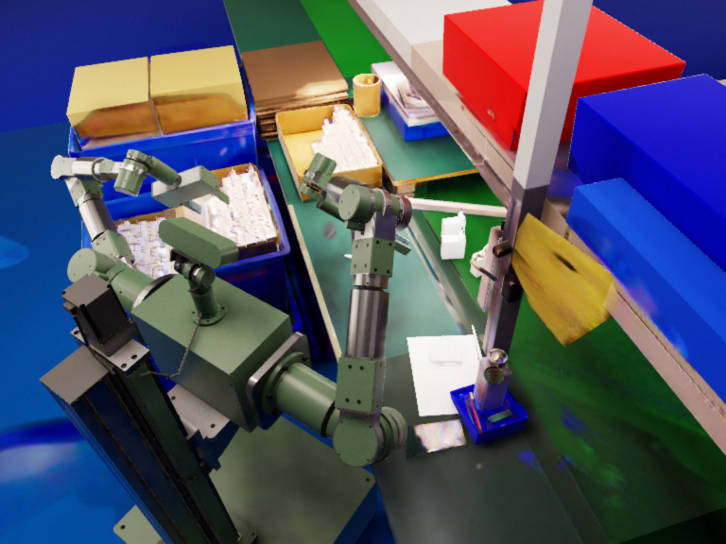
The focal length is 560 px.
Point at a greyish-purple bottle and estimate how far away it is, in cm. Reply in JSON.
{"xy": [493, 378], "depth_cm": 102.8}
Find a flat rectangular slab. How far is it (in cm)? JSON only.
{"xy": [416, 440], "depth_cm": 110.5}
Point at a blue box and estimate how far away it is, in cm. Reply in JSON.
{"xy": [642, 246], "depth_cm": 75.5}
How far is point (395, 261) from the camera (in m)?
1.479
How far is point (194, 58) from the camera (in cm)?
192.4
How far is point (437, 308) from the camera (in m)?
1.355
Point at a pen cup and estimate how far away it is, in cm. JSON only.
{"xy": [362, 83], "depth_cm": 185.4}
